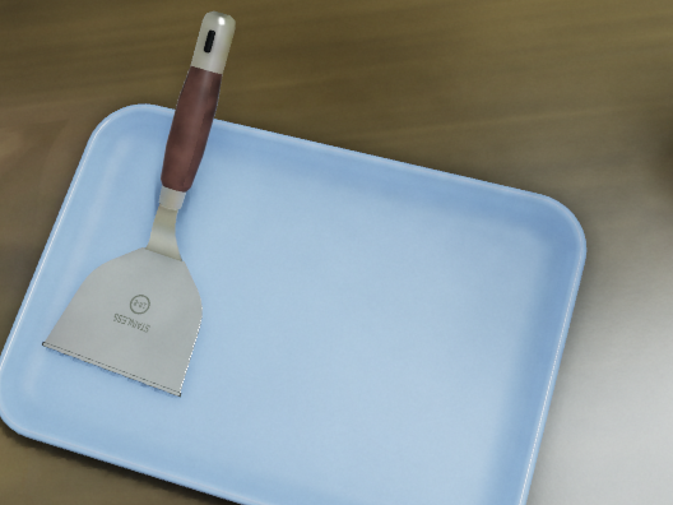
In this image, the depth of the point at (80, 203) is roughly 31.6 inches.
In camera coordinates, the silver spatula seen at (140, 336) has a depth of 30.4 inches.
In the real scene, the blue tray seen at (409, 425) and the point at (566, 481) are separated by 3.6 inches, point to point.
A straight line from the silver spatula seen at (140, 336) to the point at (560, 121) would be 11.4 inches long.
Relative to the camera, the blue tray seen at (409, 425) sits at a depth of 29.1 inches.
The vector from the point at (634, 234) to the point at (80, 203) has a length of 13.3 inches.
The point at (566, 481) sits 28.5 inches from the camera.
